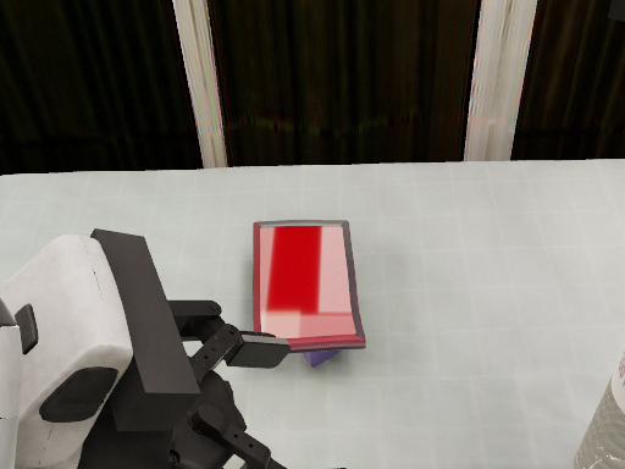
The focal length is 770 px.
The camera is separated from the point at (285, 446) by 59.8 cm.
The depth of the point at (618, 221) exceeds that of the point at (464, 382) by 11.7 cm.
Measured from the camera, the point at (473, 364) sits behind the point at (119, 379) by 33.9 cm.
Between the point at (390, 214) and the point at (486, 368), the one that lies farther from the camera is the point at (390, 214).
